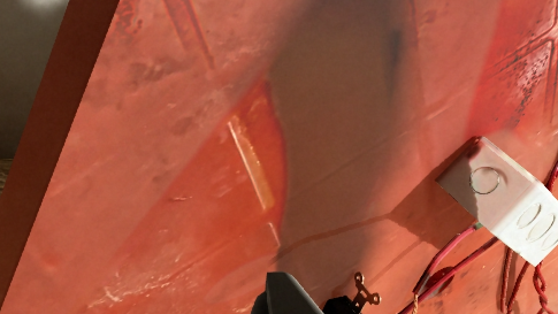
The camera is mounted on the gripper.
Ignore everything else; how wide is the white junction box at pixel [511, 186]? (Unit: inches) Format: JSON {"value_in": 1.9}
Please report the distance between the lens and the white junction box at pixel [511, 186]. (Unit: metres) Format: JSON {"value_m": 0.472}
